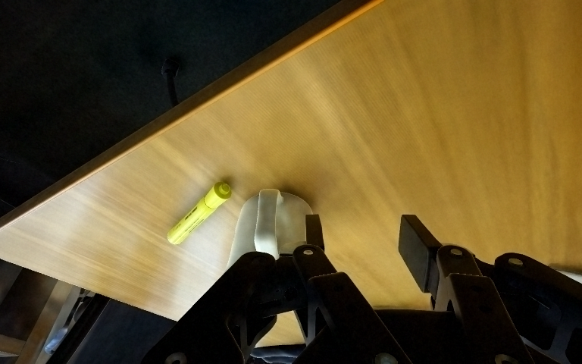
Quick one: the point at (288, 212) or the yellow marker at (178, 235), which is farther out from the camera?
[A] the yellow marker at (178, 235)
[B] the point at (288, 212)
[A]
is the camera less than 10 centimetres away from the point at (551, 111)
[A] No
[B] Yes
[A]
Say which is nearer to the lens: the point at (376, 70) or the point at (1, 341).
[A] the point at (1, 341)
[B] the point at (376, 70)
[B]
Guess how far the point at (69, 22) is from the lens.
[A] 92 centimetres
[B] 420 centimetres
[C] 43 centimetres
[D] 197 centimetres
[A]
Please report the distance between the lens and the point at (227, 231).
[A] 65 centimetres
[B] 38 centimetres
[B]
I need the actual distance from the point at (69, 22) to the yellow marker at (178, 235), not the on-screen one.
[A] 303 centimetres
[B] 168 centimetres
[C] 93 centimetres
[C]
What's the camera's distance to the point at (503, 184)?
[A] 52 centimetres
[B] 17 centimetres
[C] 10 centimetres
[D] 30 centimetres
[D]
